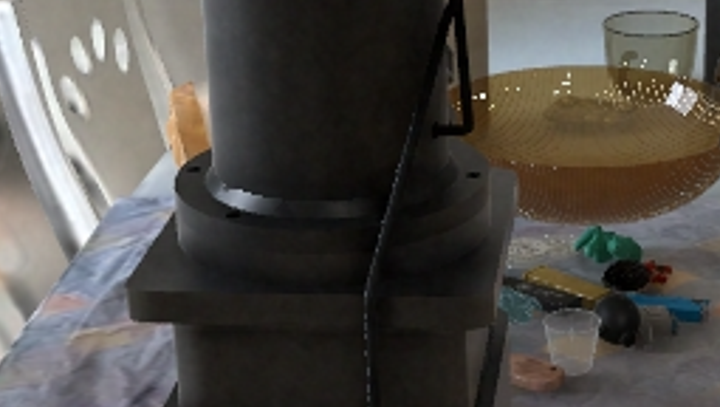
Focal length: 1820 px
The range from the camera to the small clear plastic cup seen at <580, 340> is 133.6 centimeters.
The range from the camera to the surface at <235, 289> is 73.0 centimeters.
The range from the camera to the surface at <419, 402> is 74.7 centimeters.
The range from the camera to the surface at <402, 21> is 71.9 centimeters.
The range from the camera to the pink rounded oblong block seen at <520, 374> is 133.5 centimeters.
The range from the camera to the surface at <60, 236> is 192.1 centimeters.
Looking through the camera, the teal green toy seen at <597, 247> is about 153.6 centimeters away.
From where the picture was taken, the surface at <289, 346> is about 74.7 centimeters away.
